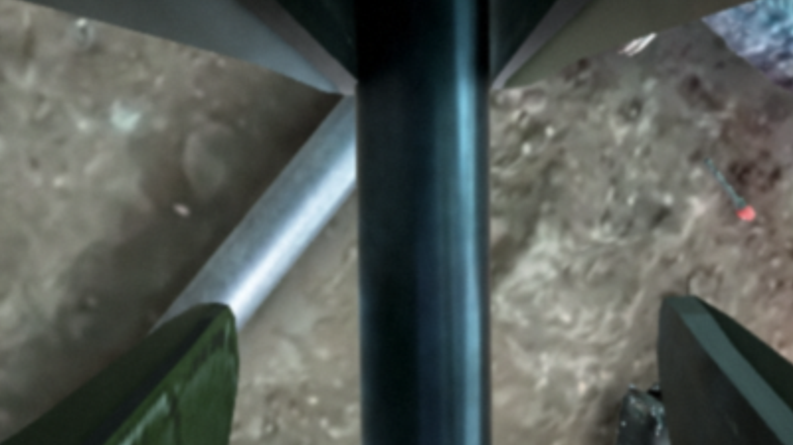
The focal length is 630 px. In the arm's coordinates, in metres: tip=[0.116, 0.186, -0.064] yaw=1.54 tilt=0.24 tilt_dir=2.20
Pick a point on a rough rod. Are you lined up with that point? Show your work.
Rough rod: at (768, 24)
Spot straight below the gripper: (436, 347)
Error right in the image ≈ 0.122 m
Error up in the image ≈ 0.066 m
Image right, in the arm's axes = (cos(yaw), sin(yaw)) = (cos(1.54), sin(1.54)) = (0.031, 1.000)
Image up, in the arm's axes = (-sin(yaw), cos(yaw)) = (-1.000, 0.031)
Move = error right · image right + error up · image up = 0.122 · (0.031, 1.000) + 0.066 · (-1.000, 0.031) = (-0.062, 0.124) m
Goal = tip + move = (0.116, 0.186) + (-0.062, 0.124) = (0.054, 0.310) m
Length of the move = √((-0.062)² + 0.124²) = 0.139 m
Lined up (within 0.02 m)? 0.139 ≥ 0.02, so no
